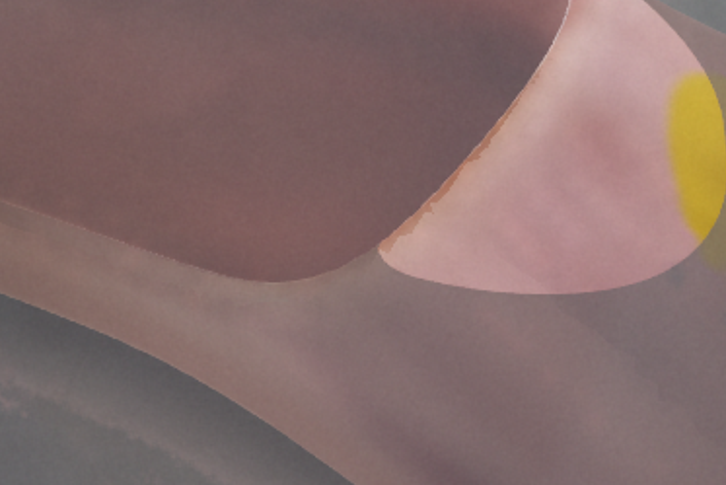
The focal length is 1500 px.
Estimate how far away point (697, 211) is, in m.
0.217
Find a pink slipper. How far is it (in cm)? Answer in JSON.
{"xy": [571, 184], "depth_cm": 20.8}
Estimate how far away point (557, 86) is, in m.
0.208
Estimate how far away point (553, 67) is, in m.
0.209
